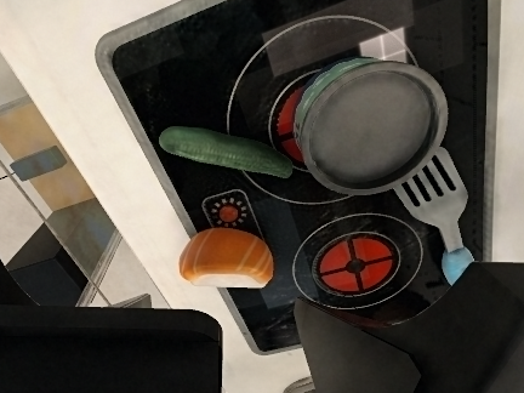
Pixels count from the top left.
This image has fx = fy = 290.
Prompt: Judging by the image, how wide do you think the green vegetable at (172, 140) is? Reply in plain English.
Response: The span of the green vegetable at (172, 140) from edge to edge is 1.7cm.

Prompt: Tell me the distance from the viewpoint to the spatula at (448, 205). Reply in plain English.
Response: From the viewpoint of this photo, the spatula at (448, 205) is 17.0cm away.

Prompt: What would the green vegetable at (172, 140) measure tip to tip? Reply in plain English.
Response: A ruler laid along the green vegetable at (172, 140) would read about 7.4cm.

